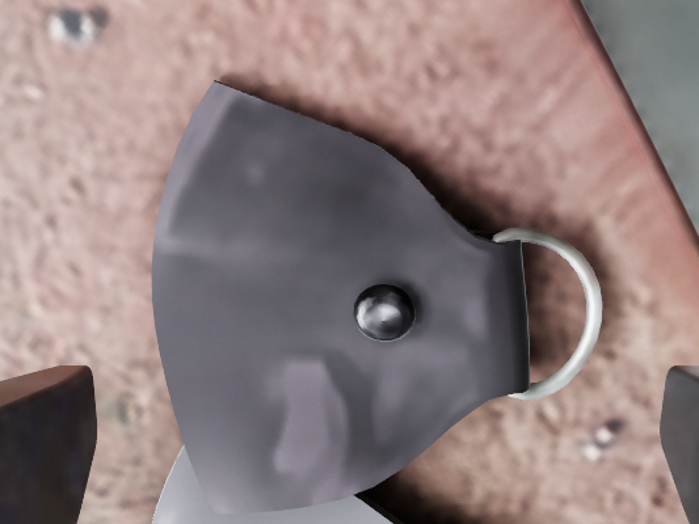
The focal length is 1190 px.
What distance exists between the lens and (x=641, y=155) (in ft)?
0.531

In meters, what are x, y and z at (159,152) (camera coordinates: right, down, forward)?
(-0.026, -0.015, 0.161)

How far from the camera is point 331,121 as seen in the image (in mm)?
160

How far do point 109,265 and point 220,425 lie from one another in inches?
1.10

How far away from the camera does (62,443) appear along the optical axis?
130mm

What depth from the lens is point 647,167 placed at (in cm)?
16.3

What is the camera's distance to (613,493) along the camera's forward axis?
0.183 metres

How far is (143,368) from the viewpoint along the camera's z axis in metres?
0.174

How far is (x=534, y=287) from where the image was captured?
0.556 ft

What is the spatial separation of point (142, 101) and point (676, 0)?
0.356ft

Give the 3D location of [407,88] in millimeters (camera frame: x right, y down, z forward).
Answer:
(8, -23, 158)

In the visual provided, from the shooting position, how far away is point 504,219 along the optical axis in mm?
165

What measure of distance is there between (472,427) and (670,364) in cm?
3.0

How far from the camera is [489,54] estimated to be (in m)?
0.156

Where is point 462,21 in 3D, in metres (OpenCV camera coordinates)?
(0.015, -0.031, 0.155)

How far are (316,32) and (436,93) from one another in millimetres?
18
